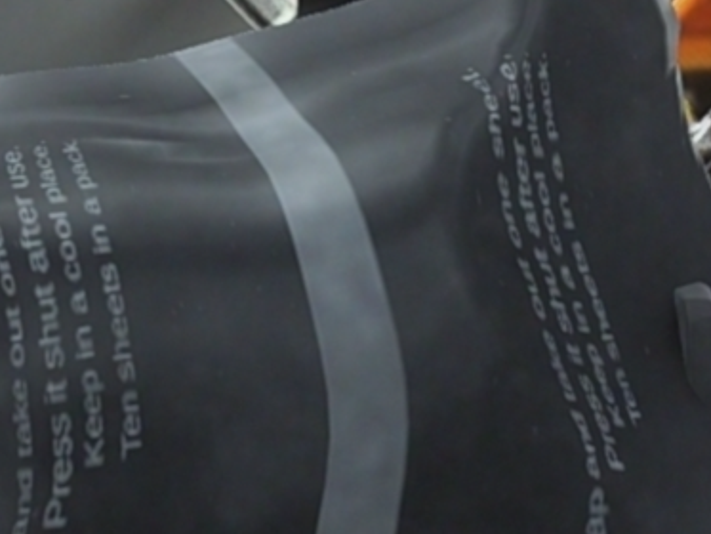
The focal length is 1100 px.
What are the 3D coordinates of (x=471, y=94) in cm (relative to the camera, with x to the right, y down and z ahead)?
(1.1, -1.6, 10.5)

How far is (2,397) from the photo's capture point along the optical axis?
0.300 ft

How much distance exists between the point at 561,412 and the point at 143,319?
0.04m

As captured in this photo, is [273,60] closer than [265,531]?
No

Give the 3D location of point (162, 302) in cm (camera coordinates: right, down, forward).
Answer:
(-1.7, 0.3, 9.6)

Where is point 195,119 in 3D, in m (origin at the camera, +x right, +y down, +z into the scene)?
(-0.017, -0.016, 0.119)

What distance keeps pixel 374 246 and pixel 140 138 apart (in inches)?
1.36

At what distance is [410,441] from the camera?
91 millimetres

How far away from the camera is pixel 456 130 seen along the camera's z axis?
10.0 centimetres

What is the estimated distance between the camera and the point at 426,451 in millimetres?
91

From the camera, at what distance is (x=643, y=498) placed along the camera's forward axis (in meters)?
0.09

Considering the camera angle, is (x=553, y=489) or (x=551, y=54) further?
(x=551, y=54)

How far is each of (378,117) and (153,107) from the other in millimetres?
29

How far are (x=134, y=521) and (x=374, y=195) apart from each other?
35mm

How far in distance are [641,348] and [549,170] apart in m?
0.02

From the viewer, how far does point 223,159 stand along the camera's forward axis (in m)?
0.11

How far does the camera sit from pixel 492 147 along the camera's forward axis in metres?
0.10

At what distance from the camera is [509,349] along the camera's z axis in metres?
0.09

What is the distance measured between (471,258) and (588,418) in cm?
1.6

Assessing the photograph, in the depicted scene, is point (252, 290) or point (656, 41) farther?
point (656, 41)

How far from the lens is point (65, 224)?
0.327ft
